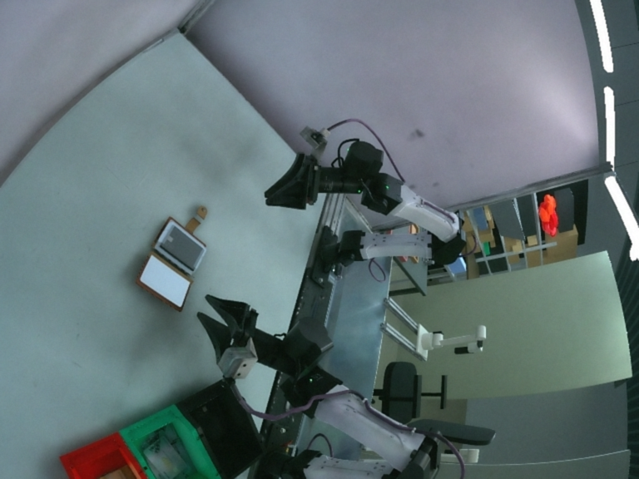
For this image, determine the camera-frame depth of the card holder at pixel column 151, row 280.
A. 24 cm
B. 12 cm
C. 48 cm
C. 48 cm
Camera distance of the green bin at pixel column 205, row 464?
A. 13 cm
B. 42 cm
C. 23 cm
B. 42 cm
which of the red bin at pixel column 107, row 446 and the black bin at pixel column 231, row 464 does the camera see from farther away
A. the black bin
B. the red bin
A. the black bin
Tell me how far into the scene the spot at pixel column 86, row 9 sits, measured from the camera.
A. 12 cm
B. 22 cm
B. 22 cm
